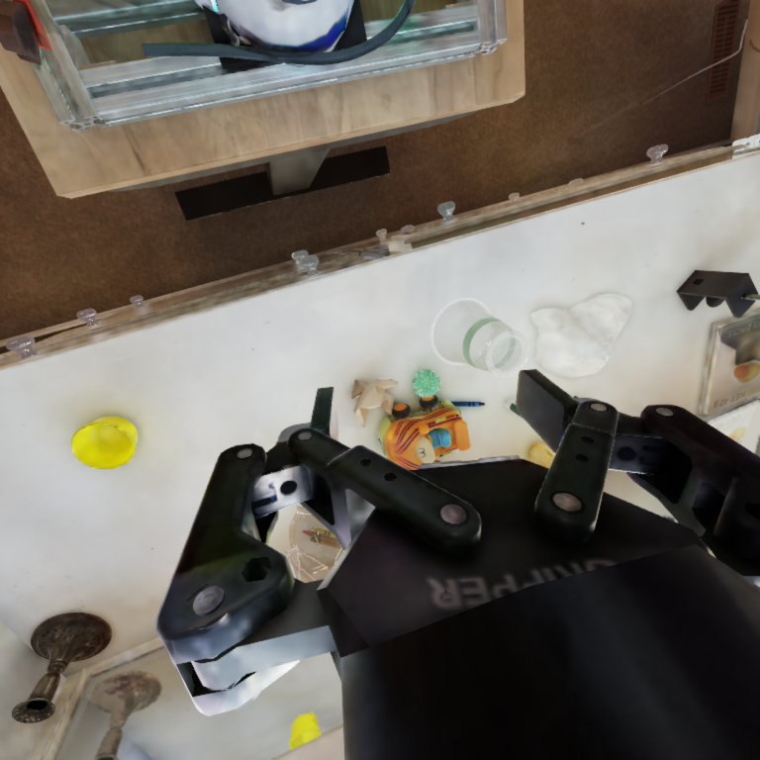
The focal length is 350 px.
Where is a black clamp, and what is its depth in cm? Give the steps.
Position in the image: (702, 282)
Endpoints: (717, 306), (719, 271)
Span in the image = √((719 - 717)² + (306 - 271)²) = 35 px
Real span ≈ 5.4 cm
Depth = focal length × real span / span in the image = 350 × 5.4 / 35 = 54.0 cm
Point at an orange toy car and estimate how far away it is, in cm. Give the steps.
Position in the image: (415, 445)
Endpoints: (381, 446), (460, 416)
Span in the image = √((460 - 381)² + (446 - 416)²) = 85 px
Real span ≈ 11.9 cm
Depth = focal length × real span / span in the image = 350 × 11.9 / 85 = 49.0 cm
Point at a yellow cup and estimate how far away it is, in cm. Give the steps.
Position in the image: (97, 445)
Endpoints: (104, 416), (104, 470)
Span in the image = 470 - 416 = 54 px
Real span ≈ 6.1 cm
Depth = focal length × real span / span in the image = 350 × 6.1 / 54 = 39.5 cm
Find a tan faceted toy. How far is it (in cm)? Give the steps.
Position in the image: (361, 412)
Endpoints: (356, 418), (387, 378)
Span in the image = √((387 - 356)² + (418 - 378)²) = 51 px
Real span ≈ 6.5 cm
Depth = focal length × real span / span in the image = 350 × 6.5 / 51 = 44.6 cm
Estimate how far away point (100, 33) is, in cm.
35.5
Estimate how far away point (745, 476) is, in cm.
8.5
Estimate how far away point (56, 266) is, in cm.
103.9
